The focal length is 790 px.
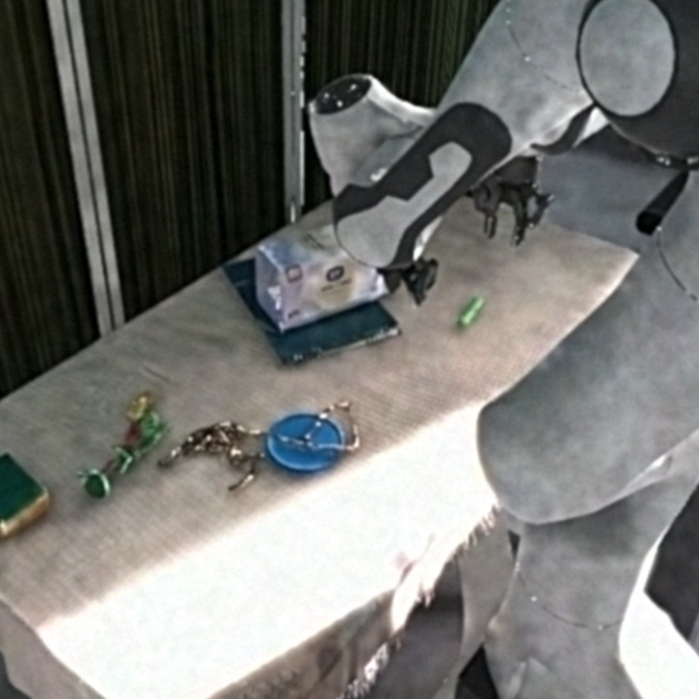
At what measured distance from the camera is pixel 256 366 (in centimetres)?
124.6

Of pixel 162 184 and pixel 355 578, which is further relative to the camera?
pixel 162 184

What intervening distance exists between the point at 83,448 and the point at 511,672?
608 mm

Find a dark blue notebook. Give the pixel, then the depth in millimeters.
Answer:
[341, 328], 1300 millimeters

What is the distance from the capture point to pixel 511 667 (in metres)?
0.819

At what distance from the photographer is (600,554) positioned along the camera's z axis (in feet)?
2.323

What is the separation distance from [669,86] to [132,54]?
117.3 cm

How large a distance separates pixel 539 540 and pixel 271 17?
1.219 m

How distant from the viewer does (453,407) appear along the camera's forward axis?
1.190 meters

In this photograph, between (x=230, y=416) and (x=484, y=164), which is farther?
(x=230, y=416)

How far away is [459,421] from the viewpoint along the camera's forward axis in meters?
1.169

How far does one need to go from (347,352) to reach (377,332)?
5.9cm

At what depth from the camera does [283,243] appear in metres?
1.280

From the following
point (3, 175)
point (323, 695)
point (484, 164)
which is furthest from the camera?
point (3, 175)

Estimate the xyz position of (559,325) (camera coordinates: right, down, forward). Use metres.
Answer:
(0.349, -0.050, 1.352)

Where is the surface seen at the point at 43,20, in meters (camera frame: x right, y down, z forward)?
(-0.494, -0.530, 1.190)

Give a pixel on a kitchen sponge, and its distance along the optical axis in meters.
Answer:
(20,493), 1.002 meters

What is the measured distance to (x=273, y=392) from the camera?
3.943 ft

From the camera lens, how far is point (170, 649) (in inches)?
35.23
